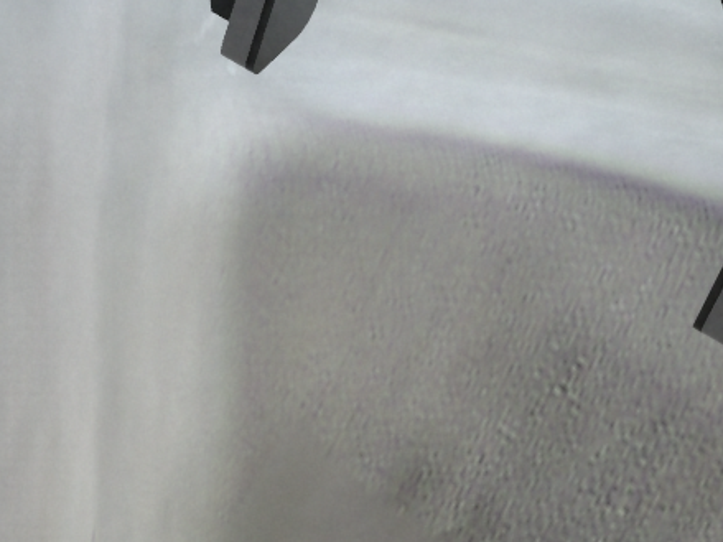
83 cm: is the surface at column 689, row 254 farther than that from the camera?
Answer:
no
Give me the direct distance from the surface at column 107, row 420 to the surface at column 224, row 210.
Answer:
5.1 cm
Is the surface at column 536, row 58 nearer to the point the photo was taken from than the surface at column 37, row 2?
Answer:
no
Estimate the distance between the camera and the surface at column 224, row 210.
Answer:
55.7 cm
what depth is the surface at column 565, row 315 at
Answer:
56.2 cm
